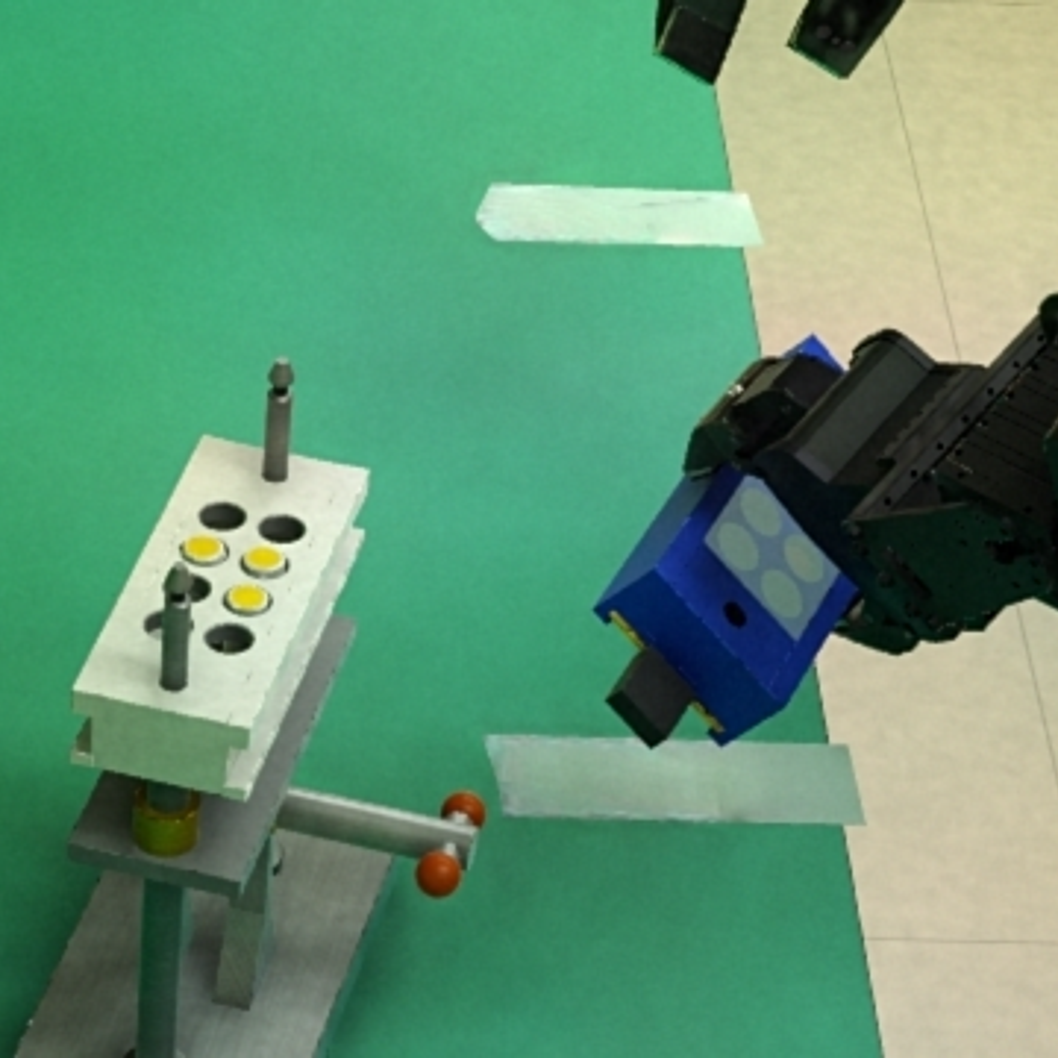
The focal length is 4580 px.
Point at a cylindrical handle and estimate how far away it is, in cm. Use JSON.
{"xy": [362, 821], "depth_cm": 157.3}
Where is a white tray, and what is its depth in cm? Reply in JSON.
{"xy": [148, 733], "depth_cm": 148.1}
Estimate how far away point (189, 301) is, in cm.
200.3
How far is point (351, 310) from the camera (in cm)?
200.7
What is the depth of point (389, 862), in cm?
169.0
